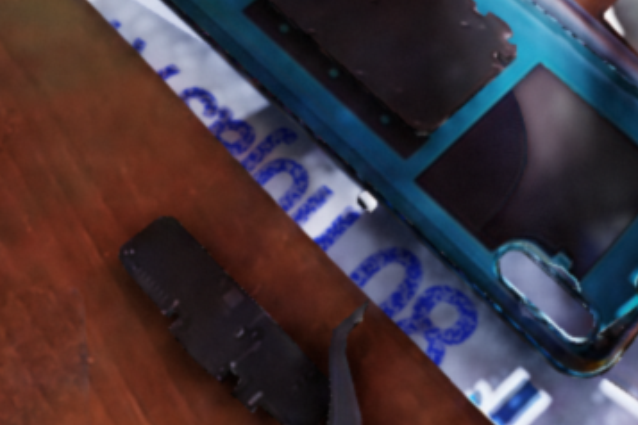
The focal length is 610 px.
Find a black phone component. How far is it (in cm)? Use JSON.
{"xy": [283, 384], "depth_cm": 14.3}
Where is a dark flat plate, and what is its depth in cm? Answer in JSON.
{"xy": [385, 38], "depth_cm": 17.2}
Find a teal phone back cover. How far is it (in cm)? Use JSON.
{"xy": [619, 181], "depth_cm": 16.9}
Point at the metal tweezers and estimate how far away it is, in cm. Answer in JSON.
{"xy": [344, 418], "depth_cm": 13.8}
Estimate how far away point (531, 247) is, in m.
0.161
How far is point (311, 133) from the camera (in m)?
0.156
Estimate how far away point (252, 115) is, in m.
0.167
